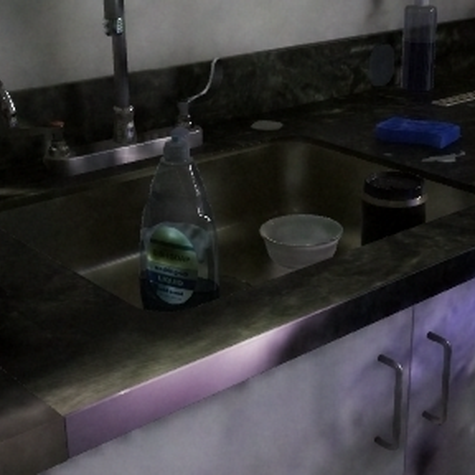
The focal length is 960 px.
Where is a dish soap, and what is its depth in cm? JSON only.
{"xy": [177, 243], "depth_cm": 110.9}
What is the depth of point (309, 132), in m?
1.481
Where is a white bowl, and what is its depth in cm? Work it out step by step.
Location: (314, 233)
Endpoints: (267, 250), (339, 224)
Size in the image = sqrt((339 - 267)^2 + (250 - 224)^2) = 77 px
True size: about 11.5 cm
Depth = focal length * true size / size in the image = 960 * 11.5 / 77 = 143.4 cm
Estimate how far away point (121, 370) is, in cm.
79.4
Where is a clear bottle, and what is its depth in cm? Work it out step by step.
Location: (414, 42)
Endpoints: (416, 92), (421, 6)
Size in the image = sqrt((421 - 416)^2 + (92 - 6)^2) = 86 px
True size: about 15.1 cm
Depth = focal length * true size / size in the image = 960 * 15.1 / 86 = 168.6 cm
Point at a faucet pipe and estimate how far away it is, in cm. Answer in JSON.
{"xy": [114, 12], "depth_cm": 114.1}
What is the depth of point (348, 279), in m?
0.970
